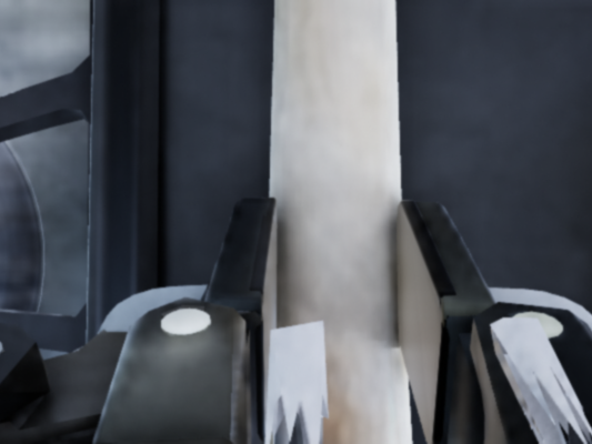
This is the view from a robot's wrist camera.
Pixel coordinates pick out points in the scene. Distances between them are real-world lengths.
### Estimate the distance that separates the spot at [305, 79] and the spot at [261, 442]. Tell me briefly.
Around 6cm, point to point.

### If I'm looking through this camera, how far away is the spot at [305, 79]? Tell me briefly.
About 11cm.

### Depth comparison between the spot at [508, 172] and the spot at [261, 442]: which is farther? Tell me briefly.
I'd go with the spot at [508, 172].

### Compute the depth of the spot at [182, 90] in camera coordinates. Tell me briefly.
The depth is 15cm.

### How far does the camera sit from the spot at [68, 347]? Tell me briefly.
About 16cm from the camera.

